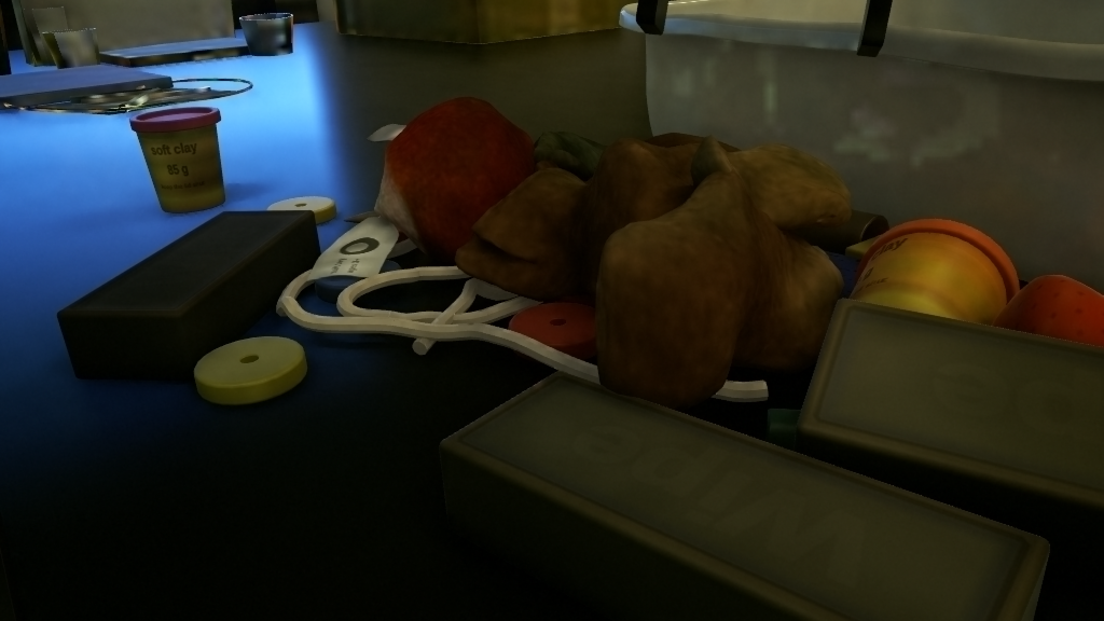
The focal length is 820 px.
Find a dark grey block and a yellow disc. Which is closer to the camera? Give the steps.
Dark grey block: at (183, 280), depth ~ 32.1 cm
Yellow disc: at (228, 367), depth ~ 29.1 cm
Comparison: 29.1 < 32.1
Closer: yellow disc
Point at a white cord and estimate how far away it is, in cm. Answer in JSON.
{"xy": [453, 317], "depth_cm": 32.8}
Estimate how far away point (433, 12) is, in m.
1.48
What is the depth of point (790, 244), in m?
0.26
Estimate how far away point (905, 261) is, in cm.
25.8
